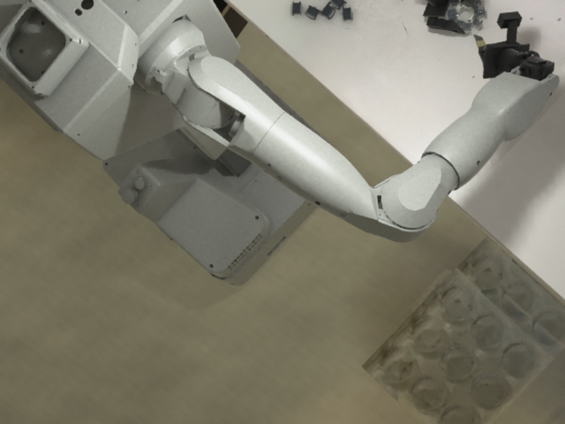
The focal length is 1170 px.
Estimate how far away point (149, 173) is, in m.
2.938
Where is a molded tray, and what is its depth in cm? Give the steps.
Pixel: (448, 371)
Opposite edges: (409, 412), (536, 280)
Span in the image = √((536 - 409)² + (412 - 280)²) = 183 px
Real span ≈ 50.7 cm
Distance = focal length · real span / span in the image = 1170 · 50.7 / 183 = 324.1 cm
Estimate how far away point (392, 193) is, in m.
2.140
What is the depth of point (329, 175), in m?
2.131
